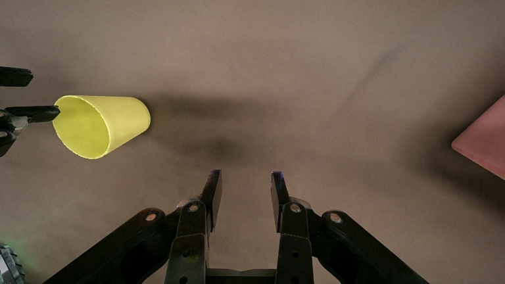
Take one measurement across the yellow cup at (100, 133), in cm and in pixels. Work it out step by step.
Physical size ≈ 7.5 cm
Opposite edges: (100, 157), (102, 96)
Size in pixels = √((102 − 100)² + (157 − 96)²) = 61 px
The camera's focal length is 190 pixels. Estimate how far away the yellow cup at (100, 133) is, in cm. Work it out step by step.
Distance = focal length × physical size ÷ size in pixels = 190 × 7.5 ÷ 61 = 23.4 cm
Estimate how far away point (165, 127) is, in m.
0.293
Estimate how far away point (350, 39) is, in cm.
21.3
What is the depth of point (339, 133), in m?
0.250
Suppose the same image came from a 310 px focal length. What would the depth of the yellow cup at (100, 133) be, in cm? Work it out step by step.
Distance = focal length × physical size ÷ size in pixels = 310 × 7.5 ÷ 61 = 38.1 cm
